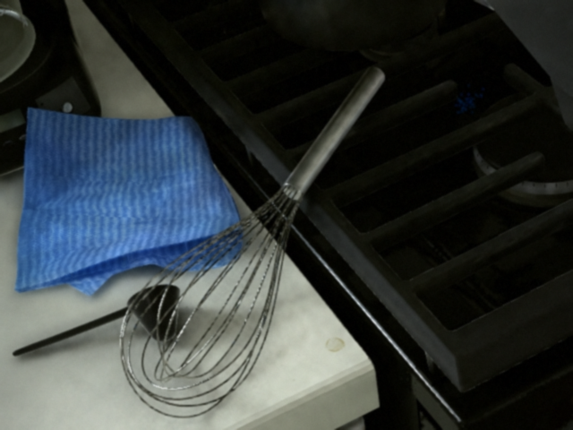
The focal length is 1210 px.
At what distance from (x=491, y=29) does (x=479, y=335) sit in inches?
12.61

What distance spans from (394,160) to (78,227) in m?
0.229

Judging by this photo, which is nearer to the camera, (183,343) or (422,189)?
(183,343)

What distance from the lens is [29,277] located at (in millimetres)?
825

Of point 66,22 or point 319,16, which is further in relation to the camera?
point 66,22

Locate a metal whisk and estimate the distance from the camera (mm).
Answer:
(368, 79), 846 mm

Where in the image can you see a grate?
(491, 336)

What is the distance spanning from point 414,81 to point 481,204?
164 mm

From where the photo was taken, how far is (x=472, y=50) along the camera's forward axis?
1010mm

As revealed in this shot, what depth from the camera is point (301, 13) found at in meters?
0.895

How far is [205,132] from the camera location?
0.939 metres

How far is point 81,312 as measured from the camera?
79.7 cm

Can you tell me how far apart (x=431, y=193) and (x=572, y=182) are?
104 mm

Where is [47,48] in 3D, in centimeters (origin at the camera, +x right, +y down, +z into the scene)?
(-19.2, -13.3, 96.6)

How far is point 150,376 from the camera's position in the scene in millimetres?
747

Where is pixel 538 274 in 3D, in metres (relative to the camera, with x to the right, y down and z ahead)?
(0.169, 0.040, 0.810)

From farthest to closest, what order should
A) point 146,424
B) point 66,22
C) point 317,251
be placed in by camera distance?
point 66,22, point 317,251, point 146,424

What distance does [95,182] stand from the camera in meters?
0.893

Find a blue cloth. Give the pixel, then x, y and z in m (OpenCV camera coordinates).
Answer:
(89, 187), at (-0.145, -0.020, 0.889)

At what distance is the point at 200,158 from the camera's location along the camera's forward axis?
35.14 inches
